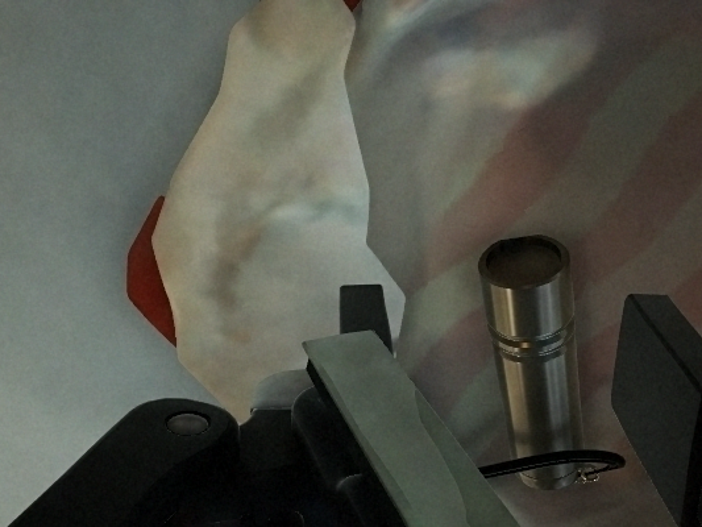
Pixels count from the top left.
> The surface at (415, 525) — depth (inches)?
3.5 inches
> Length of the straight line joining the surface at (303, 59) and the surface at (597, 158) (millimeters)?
109 millimeters
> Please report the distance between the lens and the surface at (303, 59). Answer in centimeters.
21.7 centimeters
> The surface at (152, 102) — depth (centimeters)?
28.8 centimeters
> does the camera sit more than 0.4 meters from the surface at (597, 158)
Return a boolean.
False
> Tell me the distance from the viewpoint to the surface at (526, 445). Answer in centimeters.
32.7 centimeters
